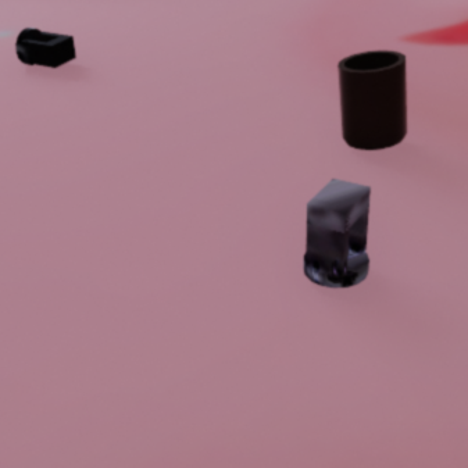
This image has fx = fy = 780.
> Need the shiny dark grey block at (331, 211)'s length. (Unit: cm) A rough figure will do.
2 cm
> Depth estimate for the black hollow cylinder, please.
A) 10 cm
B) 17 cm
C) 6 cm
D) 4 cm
B
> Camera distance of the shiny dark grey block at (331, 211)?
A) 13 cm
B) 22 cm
A
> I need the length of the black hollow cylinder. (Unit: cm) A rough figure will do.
2 cm
